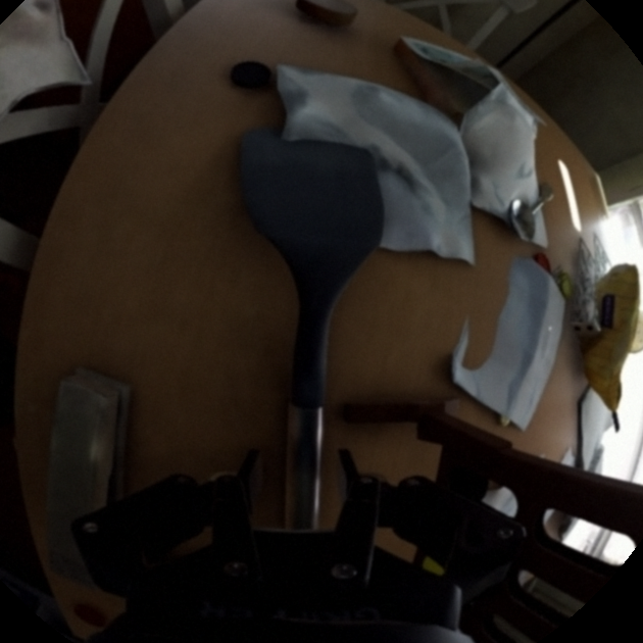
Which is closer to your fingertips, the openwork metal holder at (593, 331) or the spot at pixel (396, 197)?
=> the spot at pixel (396, 197)
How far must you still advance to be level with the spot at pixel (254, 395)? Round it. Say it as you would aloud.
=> one centimetre
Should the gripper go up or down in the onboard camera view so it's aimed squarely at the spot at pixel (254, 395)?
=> up
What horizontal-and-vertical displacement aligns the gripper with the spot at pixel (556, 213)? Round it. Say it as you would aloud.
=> right thirty-five centimetres; up twenty-three centimetres
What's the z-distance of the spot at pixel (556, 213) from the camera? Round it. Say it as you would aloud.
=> twenty-seven centimetres
